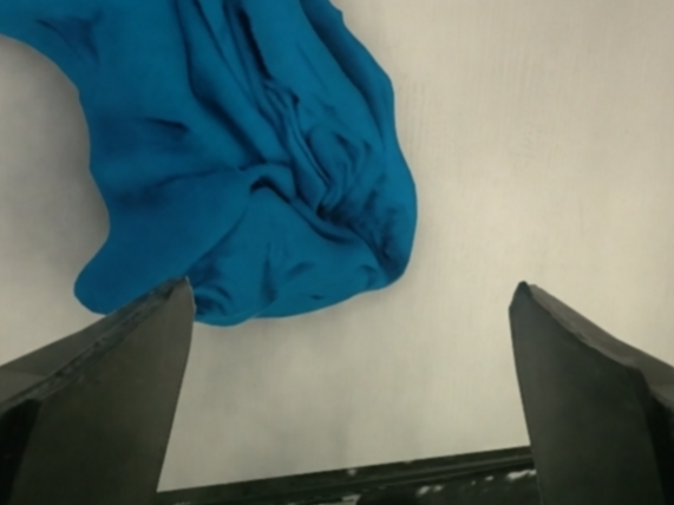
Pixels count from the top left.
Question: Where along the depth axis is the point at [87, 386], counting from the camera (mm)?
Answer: Approximately 93 millimeters

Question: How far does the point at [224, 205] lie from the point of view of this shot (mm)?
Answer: Approximately 235 millimeters

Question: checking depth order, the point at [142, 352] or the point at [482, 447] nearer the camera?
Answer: The point at [142, 352]

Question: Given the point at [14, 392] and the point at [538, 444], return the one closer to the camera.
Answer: The point at [14, 392]

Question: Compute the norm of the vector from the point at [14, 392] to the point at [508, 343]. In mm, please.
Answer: Approximately 357 millimeters

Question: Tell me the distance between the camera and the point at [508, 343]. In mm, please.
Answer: Approximately 397 millimeters

